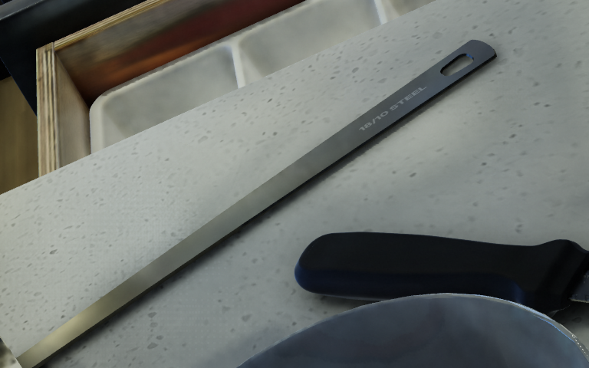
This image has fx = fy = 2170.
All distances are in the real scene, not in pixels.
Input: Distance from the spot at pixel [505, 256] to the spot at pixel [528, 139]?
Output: 9.9 centimetres.
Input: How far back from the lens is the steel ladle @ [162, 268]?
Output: 94.5 centimetres.
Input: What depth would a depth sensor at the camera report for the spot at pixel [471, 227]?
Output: 88.2 centimetres.
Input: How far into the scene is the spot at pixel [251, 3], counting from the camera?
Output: 130.7 centimetres.
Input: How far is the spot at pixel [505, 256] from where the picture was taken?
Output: 82.6 centimetres.
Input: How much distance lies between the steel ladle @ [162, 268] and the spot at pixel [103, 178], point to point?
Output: 10.1 centimetres.
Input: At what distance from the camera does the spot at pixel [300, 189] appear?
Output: 95.1 centimetres.
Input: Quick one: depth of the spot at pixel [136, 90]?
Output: 132.2 centimetres.
